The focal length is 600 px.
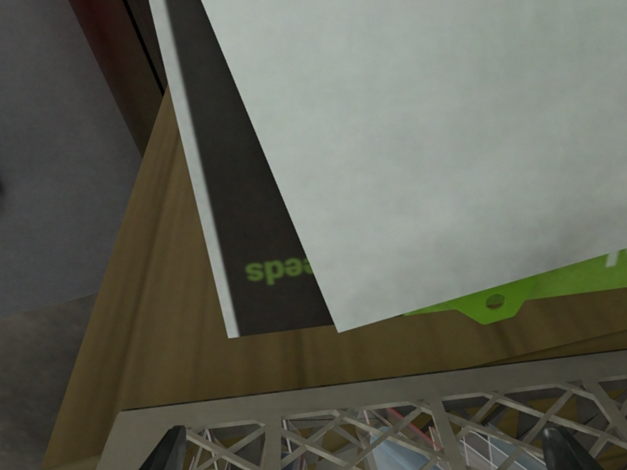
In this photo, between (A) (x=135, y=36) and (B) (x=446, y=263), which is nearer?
(B) (x=446, y=263)

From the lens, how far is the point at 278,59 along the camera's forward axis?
0.392ft

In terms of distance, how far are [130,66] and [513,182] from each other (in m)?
0.647

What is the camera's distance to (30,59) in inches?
23.99

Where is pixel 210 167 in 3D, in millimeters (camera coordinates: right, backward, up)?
(-27, -160, 18)

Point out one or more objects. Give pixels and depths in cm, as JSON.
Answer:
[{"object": "white basket", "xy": [260, 414], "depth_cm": 22.2}]

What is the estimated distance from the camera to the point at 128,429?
0.221m

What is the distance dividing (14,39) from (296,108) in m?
0.577

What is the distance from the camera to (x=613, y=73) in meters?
0.127

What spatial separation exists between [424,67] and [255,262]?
3.18 inches

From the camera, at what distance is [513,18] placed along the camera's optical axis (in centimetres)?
11.9

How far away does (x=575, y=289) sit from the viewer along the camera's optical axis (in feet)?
0.642

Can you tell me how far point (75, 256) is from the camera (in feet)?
2.447

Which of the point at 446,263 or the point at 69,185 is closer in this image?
the point at 446,263

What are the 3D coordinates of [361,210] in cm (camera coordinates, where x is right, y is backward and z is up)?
(1.1, -14.1, 0.6)

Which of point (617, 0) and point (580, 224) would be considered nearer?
point (617, 0)

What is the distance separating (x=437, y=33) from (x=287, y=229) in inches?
2.90

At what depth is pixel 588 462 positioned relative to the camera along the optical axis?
112 mm
